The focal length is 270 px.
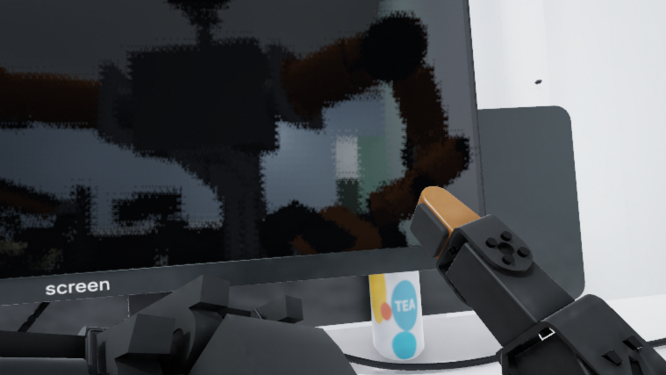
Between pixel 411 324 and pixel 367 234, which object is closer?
pixel 367 234

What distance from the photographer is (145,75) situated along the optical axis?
20.9cm

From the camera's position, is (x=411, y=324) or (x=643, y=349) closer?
(x=643, y=349)

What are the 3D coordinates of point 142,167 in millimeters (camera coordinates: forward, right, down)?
(207, -143, -15)

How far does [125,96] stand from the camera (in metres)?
0.207

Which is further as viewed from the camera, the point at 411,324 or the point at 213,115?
the point at 411,324

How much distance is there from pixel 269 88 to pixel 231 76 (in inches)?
1.21

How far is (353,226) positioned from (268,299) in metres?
0.170

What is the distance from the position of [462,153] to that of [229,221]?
0.621 ft

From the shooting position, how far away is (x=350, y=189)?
0.213 metres

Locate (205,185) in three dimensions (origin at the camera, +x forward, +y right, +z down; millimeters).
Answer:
(208, -96, -1)

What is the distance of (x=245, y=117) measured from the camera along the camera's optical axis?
0.692 feet

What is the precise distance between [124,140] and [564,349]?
10.78 inches

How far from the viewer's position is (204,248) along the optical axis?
20.7 centimetres

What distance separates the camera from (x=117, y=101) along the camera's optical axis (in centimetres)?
20.7

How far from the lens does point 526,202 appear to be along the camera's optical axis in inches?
13.48

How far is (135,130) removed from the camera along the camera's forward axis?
207 mm
